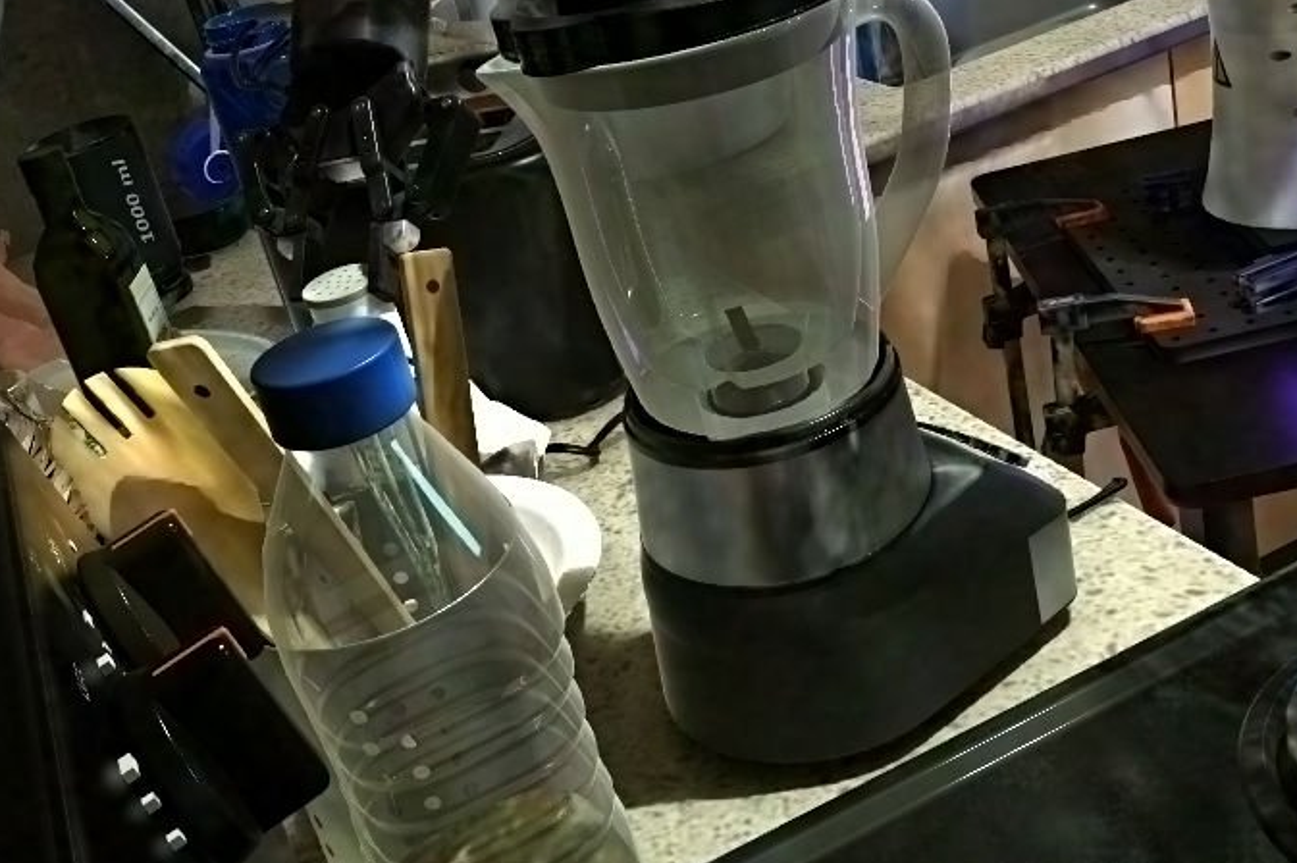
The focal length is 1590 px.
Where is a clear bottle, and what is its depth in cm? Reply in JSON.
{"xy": [457, 748], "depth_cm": 42.2}
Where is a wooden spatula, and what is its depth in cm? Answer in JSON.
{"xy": [436, 368], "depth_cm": 63.9}
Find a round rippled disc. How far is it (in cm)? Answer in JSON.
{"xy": [0, 403], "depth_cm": 58.7}
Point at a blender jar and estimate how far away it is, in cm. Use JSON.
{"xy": [700, 180], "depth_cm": 60.5}
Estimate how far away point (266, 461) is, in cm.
59.8
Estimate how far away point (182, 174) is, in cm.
133.0
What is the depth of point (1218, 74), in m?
1.140
